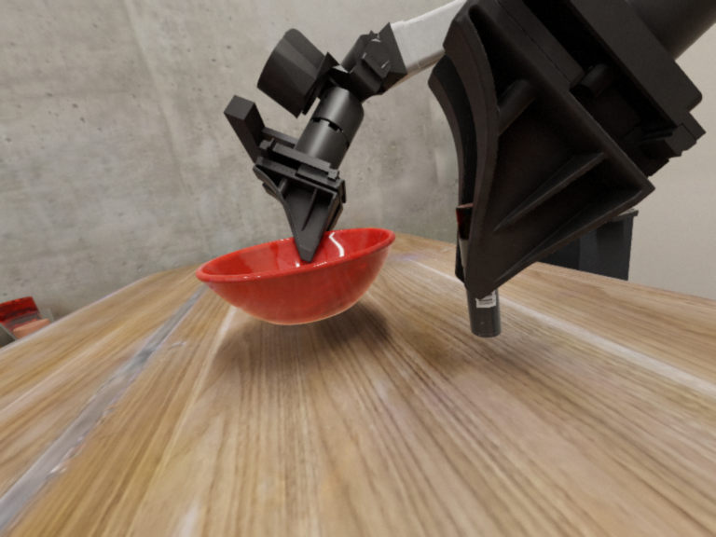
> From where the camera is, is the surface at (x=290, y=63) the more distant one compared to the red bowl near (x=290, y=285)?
Yep
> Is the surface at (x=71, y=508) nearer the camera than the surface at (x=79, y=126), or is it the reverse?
The surface at (x=71, y=508) is closest.
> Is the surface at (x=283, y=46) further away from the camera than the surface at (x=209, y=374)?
Yep
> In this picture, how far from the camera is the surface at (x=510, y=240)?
Depth: 133 millimeters.
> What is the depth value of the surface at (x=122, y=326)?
About 396 millimeters from the camera.
